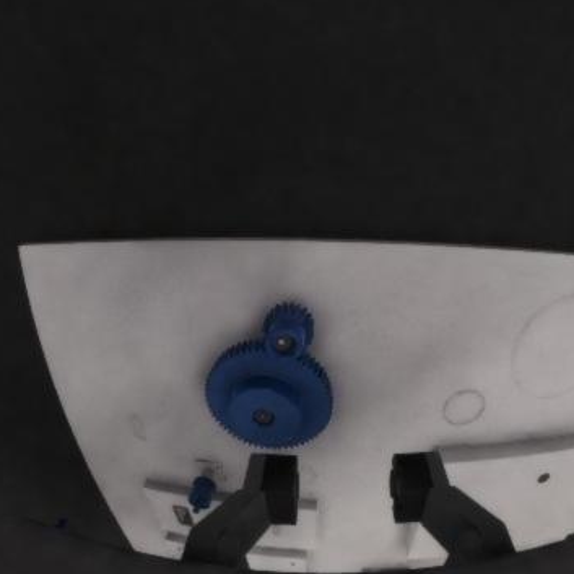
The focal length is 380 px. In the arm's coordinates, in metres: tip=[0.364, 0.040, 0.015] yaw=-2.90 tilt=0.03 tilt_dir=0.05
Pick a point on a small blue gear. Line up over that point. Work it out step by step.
Small blue gear: at (285, 322)
Going straight down, the gripper lands at: (343, 364)
Error right in the picture ≈ -0.024 m
Error up in the picture ≈ 0.030 m
Picture right, in the arm's axes = (cos(yaw), sin(yaw)) = (cos(-2.90), sin(-2.90)) = (-0.971, -0.239)
Picture up, in the arm's axes = (-sin(yaw), cos(yaw)) = (0.239, -0.971)
Move = error right * picture right + error up * picture up = -0.024 * (-0.971, -0.239) + 0.030 * (0.239, -0.971) = (0.030, -0.023) m
Target = tip + move = (0.364, 0.040) + (0.030, -0.023) = (0.394, 0.017) m
Distance to move = sqrt(0.030^2 + (-0.023)^2) = 0.038 m
Lined up to begin with (within 0.02 m)? 0.038 >= 0.02, so no
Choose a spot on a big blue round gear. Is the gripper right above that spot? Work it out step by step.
Big blue round gear: at (306, 413)
Going straight down, the gripper lands at: (343, 364)
Error right in the picture ≈ -0.018 m
Error up in the picture ≈ -0.021 m
Picture right, in the arm's axes = (cos(yaw), sin(yaw)) = (cos(-2.90), sin(-2.90)) = (-0.971, -0.239)
Picture up, in the arm's axes = (-sin(yaw), cos(yaw)) = (0.239, -0.971)
Move = error right * picture right + error up * picture up = -0.018 * (-0.971, -0.239) + (-0.021) * (0.239, -0.971) = (0.012, 0.025) m
Target = tip + move = (0.364, 0.040) + (0.012, 0.025) = (0.376, 0.065) m
Distance to move = sqrt(0.012^2 + 0.025^2) = 0.028 m
Lined up (within 0.02 m)? 0.028 >= 0.02, so no
